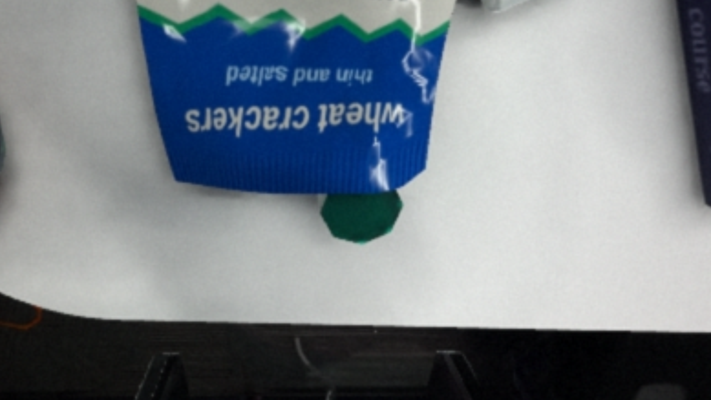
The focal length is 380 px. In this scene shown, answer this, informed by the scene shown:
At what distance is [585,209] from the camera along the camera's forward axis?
0.848ft

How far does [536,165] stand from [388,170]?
0.113 metres

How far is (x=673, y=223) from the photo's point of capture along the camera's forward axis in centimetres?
27.4

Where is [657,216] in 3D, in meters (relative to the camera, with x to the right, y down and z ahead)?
(0.176, 0.014, 0.269)

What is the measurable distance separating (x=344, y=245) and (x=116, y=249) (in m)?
0.148

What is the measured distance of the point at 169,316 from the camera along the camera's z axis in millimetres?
242

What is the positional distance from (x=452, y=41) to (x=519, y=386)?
0.917 metres

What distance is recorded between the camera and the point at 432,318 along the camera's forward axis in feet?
0.915

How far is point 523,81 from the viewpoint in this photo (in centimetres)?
21.8

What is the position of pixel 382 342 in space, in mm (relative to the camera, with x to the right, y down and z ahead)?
(69, 503, 1293)

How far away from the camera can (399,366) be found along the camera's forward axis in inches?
53.29

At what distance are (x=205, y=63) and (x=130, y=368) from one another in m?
1.433

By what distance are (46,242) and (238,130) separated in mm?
159

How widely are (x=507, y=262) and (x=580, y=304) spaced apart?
7.1 cm

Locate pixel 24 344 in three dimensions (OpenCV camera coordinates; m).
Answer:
(-1.156, 0.503, 1.061)

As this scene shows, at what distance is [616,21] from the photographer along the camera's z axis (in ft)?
0.704

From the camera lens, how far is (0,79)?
167 mm

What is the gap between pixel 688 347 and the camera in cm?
80.3
